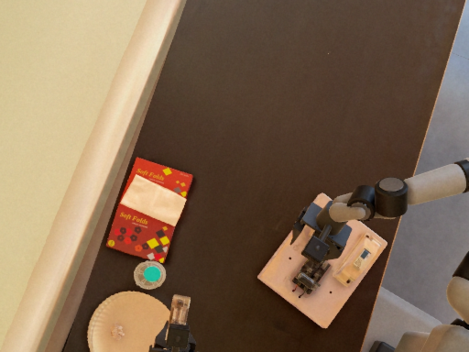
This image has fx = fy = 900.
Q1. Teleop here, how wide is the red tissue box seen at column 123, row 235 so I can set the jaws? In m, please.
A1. 0.09

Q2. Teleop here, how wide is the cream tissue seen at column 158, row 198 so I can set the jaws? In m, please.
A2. 0.07

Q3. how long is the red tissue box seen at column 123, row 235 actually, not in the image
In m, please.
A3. 0.13

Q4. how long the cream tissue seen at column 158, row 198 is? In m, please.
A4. 0.13

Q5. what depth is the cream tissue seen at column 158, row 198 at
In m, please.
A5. 2.03

